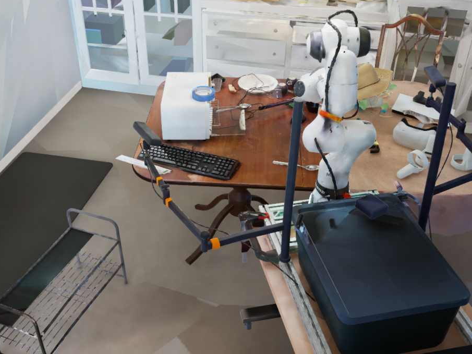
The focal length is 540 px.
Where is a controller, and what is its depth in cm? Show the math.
Pixel: (407, 172)
Edges: (397, 171), (426, 156)
Apparent span = sqrt((426 - 397)^2 + (171 - 156)^2) = 33 px
Real span ≈ 13.4 cm
Depth = focal length * real span / apparent span = 540 * 13.4 / 33 = 219.3 cm
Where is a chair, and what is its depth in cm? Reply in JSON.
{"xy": [384, 26], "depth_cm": 346.0}
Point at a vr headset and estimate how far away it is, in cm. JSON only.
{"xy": [420, 141], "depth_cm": 240.8}
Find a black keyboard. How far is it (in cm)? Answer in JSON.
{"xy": [186, 159], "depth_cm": 240.8}
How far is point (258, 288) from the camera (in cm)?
282.2
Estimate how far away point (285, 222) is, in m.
1.750
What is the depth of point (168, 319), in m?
2.665
